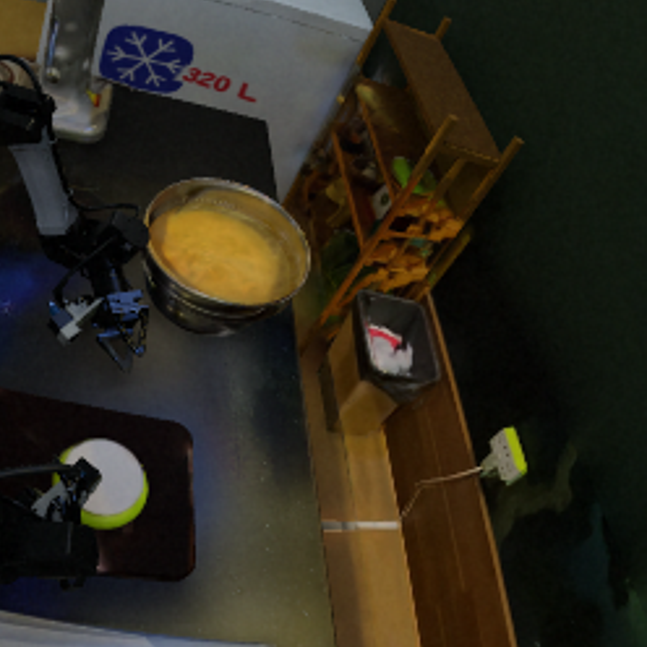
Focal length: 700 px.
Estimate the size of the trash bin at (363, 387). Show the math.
Real size: about 49.6 cm
Opposite edges: (349, 432), (414, 302)
Apparent size = sqrt((414 - 349)^2 + (432 - 302)^2) = 145 px
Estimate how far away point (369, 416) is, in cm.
225.4
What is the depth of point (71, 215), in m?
1.045
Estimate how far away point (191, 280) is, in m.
1.200
